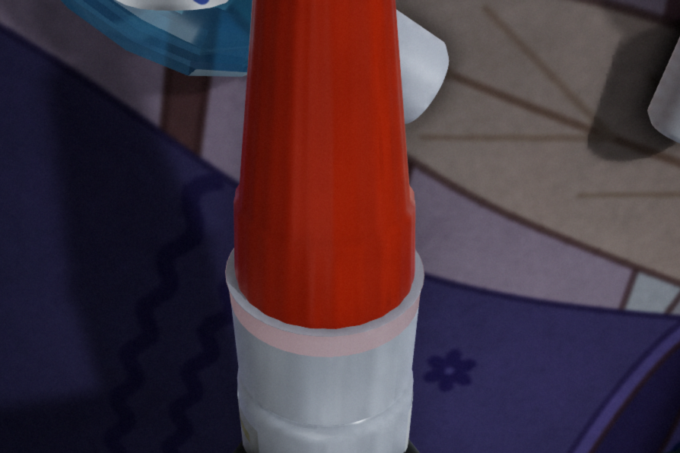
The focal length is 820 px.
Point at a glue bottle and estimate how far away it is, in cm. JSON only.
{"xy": [332, 391], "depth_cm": 8.4}
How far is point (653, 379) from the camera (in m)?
0.152
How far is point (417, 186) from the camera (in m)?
0.129
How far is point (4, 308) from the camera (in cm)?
14.1
